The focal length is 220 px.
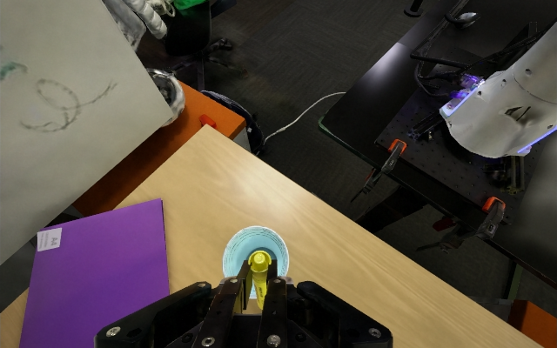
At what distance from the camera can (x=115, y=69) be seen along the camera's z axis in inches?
19.64

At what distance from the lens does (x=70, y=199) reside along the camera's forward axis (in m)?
0.569

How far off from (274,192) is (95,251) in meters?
0.362

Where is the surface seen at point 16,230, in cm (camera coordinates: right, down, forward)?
(-59.4, 12.7, 50.0)

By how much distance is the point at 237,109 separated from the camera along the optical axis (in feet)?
3.508

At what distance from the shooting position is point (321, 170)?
1354 millimetres

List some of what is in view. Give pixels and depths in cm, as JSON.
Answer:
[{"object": "office chair", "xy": [193, 30], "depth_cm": 120.2}]

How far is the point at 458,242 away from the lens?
471mm

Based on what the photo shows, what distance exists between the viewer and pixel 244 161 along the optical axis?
0.516m

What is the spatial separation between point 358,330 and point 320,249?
0.345m

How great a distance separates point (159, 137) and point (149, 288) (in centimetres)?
57.5

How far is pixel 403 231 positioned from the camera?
1.195 meters

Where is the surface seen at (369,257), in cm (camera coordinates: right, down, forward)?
(17.5, 16.2, 42.4)

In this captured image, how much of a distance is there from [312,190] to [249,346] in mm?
1228

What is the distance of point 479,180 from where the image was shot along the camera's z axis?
473mm

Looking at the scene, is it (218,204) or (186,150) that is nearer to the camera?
(218,204)

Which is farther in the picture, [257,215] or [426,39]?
[426,39]

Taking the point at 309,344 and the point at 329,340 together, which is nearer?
the point at 309,344
